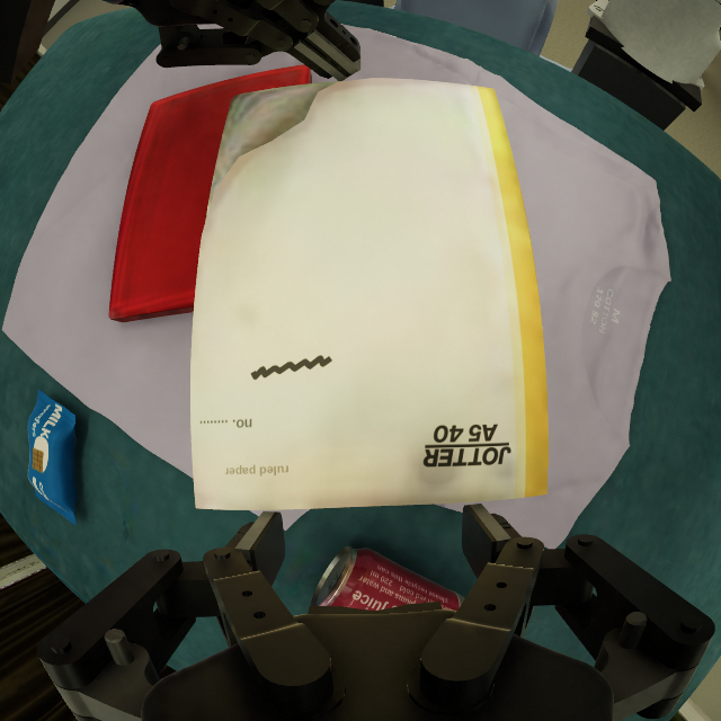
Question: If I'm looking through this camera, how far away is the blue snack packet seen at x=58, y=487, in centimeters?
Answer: 21.7 centimeters

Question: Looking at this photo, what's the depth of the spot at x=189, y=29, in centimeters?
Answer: 11.9 centimeters

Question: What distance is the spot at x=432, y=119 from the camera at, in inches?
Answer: 6.0 inches

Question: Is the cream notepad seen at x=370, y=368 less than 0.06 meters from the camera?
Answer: no

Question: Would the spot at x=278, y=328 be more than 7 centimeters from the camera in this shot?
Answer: yes

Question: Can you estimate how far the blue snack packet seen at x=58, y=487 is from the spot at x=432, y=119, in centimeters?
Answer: 37.4 centimeters

